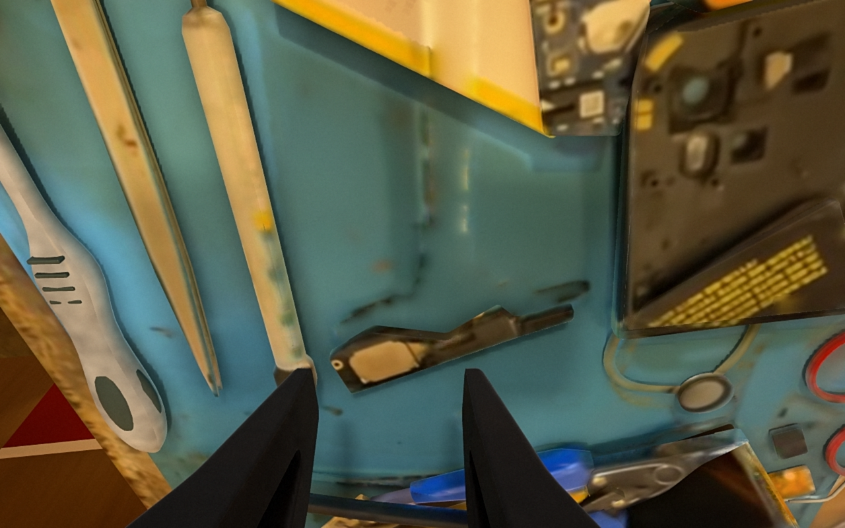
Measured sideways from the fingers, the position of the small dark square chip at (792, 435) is five inches right.
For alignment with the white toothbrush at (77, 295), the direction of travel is left.
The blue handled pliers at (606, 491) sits four inches from the gripper's fingertips.
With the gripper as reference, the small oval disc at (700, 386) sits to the right.
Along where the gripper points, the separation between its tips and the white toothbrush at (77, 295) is one inch.
